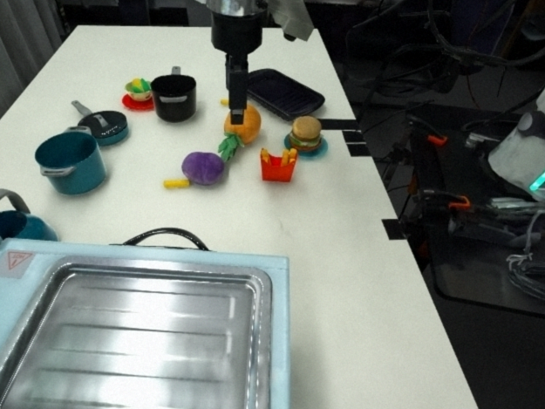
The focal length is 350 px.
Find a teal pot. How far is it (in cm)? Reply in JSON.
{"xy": [70, 173], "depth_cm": 65.2}
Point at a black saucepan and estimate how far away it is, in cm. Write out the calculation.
Position in the image: (177, 105)
Edges: (152, 99), (196, 90)
Size in the image = sqrt((196 - 152)^2 + (99 - 90)^2) = 45 px
True size ≈ 10.8 cm
Depth = focal length * true size / size in the image = 350 * 10.8 / 45 = 84.0 cm
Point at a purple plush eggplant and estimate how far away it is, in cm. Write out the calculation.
Position in the image: (200, 170)
Edges: (181, 167), (224, 170)
Size in the image = sqrt((224 - 181)^2 + (170 - 167)^2) = 43 px
True size ≈ 8.7 cm
Depth = focal length * true size / size in the image = 350 * 8.7 / 43 = 70.8 cm
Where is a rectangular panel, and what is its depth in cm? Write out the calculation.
Position in the image: (200, 340)
Edges: (3, 345), (270, 345)
Size in the image = 270 - 3 = 267 px
True size ≈ 22.8 cm
Depth = focal length * true size / size in the image = 350 * 22.8 / 267 = 29.9 cm
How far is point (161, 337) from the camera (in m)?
0.312
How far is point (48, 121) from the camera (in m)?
0.876
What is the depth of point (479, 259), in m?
0.616
